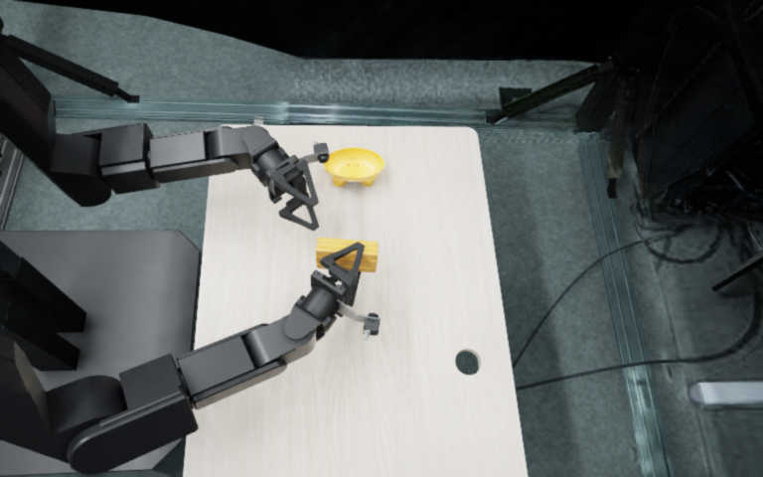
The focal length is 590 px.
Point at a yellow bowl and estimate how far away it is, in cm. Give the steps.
Pixel: (358, 167)
Opposite edges: (323, 166), (383, 166)
Size in the image = 383 - 323 = 60 px
Physical size ≈ 12.5 cm
Distance = focal length * physical size / size in the image = 590 * 12.5 / 60 = 122.9 cm
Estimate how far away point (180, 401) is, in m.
0.818
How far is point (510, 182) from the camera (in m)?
2.043
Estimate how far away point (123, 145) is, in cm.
104.1
